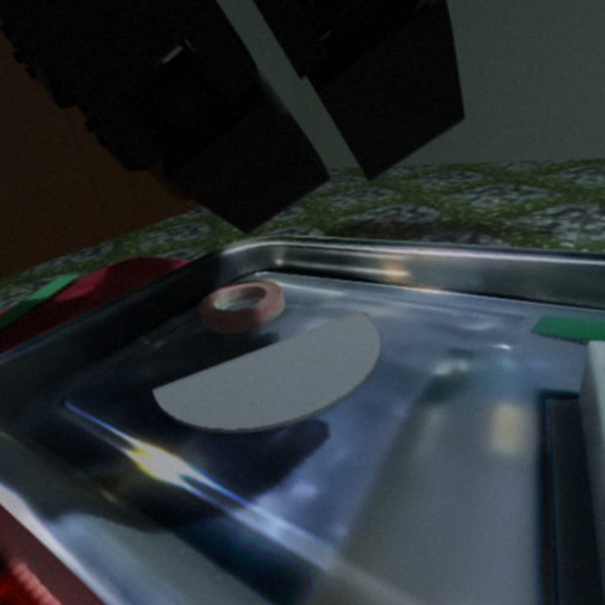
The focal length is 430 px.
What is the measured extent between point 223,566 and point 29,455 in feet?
0.278

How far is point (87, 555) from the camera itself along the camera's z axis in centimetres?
9.3

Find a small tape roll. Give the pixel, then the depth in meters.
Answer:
[228,322], 0.208 meters

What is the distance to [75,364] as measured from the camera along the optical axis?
0.206 meters

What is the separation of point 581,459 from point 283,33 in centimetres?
12.4

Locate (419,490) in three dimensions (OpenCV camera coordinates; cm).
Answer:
(3.1, 5.1, 11.3)

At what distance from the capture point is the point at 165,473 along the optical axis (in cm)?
13.5

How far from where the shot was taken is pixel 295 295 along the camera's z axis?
239 millimetres

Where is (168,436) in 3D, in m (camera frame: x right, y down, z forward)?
(-0.047, 0.047, 0.150)

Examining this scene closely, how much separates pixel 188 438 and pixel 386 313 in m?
0.106

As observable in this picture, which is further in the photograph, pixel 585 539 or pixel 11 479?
pixel 11 479

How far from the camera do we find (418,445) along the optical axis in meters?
0.127

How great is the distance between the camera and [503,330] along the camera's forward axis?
0.174m

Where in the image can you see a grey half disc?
[260, 384]

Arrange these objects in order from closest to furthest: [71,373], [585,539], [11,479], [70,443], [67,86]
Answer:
[67,86]
[585,539]
[11,479]
[70,443]
[71,373]

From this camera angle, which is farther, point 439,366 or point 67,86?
point 439,366

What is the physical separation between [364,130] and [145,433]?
128mm

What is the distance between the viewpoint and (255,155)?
80 millimetres

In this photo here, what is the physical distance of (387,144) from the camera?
8.6 centimetres
